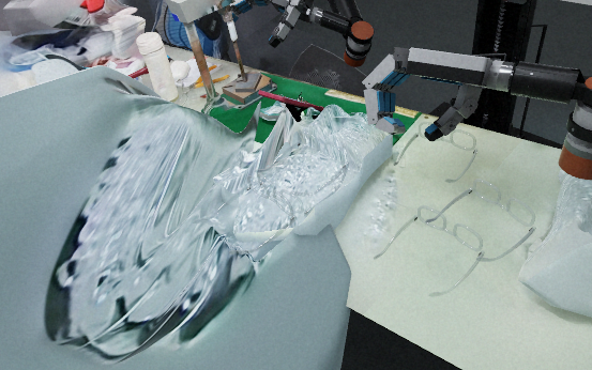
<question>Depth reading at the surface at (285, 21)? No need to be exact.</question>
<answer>about 49 inches</answer>
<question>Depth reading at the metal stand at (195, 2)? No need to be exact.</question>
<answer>about 40 inches</answer>
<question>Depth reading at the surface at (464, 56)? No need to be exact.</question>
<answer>about 25 inches</answer>
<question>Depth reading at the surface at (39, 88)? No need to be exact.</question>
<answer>about 41 inches</answer>
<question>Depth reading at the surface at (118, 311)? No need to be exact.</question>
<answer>about 31 inches</answer>
